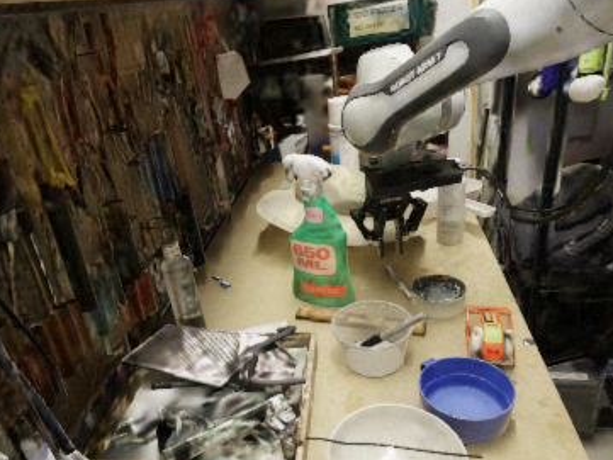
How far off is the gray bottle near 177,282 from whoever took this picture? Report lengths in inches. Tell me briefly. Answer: I'd estimate 29.0 inches.
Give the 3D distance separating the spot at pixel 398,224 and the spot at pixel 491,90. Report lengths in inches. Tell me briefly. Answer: About 41.6 inches, straight-line.
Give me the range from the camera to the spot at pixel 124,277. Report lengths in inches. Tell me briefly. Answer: 28.2 inches, roughly.
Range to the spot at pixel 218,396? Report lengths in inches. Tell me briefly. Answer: I'd estimate 25.1 inches.
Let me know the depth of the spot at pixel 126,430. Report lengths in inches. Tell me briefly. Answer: I'd estimate 23.5 inches.
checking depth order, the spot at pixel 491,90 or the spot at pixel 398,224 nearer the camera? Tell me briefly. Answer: The spot at pixel 398,224 is in front.
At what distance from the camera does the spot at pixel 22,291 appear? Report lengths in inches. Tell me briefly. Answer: Looks like 20.5 inches.
